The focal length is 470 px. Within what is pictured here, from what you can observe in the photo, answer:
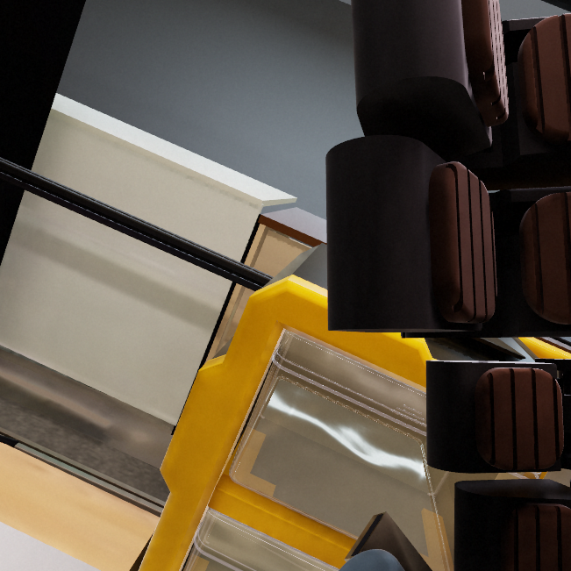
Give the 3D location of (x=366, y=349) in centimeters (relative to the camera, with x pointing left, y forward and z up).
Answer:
(-3.1, 18.3, -2.5)

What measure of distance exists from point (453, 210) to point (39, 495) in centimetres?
52.8

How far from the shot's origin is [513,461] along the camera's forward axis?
0.082 metres

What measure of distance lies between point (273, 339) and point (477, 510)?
4.45 inches

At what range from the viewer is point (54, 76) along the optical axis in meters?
1.285

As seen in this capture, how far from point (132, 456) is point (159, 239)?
0.718 metres

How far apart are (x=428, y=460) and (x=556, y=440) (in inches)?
0.90

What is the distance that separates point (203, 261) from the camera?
1.086 meters

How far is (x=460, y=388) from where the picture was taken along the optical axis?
8.5 cm

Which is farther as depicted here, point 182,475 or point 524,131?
point 182,475

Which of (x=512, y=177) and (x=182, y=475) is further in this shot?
(x=182, y=475)

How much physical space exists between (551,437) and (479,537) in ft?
0.076

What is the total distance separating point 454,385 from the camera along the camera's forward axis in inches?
3.34

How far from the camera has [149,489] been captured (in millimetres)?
1337

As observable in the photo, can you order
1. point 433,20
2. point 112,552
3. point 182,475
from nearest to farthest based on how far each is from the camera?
1. point 433,20
2. point 182,475
3. point 112,552

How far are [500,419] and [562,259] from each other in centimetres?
3.4

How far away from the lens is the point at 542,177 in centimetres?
7.2

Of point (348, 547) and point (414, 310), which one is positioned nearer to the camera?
point (414, 310)

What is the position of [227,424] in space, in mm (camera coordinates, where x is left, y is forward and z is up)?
(24, 199, -58)

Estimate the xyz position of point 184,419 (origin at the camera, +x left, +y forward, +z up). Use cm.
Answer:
(4.3, 20.3, -5.7)

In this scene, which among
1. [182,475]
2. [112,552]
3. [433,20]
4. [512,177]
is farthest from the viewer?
[112,552]

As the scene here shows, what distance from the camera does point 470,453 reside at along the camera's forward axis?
83mm

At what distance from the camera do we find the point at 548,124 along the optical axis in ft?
0.202
